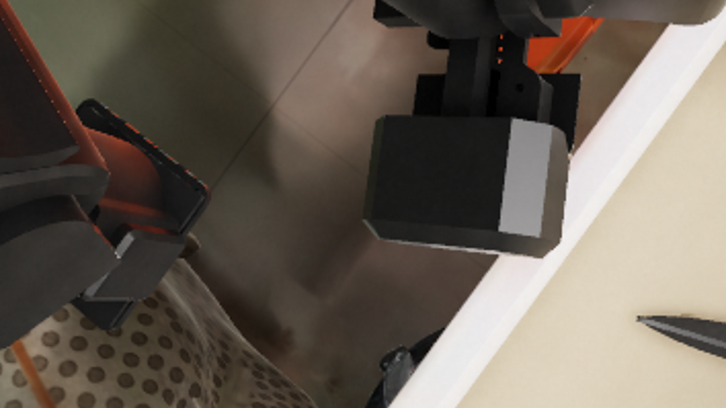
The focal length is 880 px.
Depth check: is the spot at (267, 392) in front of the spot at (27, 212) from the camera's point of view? No
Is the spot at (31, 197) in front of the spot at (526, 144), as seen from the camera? Yes
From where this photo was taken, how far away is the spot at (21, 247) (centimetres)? 21.2 cm
